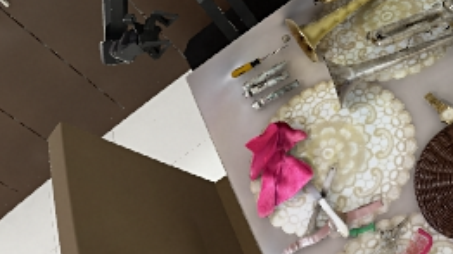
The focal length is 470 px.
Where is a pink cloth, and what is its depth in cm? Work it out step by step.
Position in the image: (270, 156)
Edge pixels: (273, 122), (286, 200)
Span in pixels = √((286 − 273)² + (200 − 122)²) = 79 px
Actual span ≈ 17.0 cm
Depth = focal length × actual span ÷ span in pixels = 470 × 17.0 ÷ 79 = 101.1 cm
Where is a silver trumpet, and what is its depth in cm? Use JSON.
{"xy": [452, 6], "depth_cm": 95.1}
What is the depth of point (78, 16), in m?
2.048
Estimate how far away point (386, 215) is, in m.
0.839
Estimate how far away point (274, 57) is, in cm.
118.1
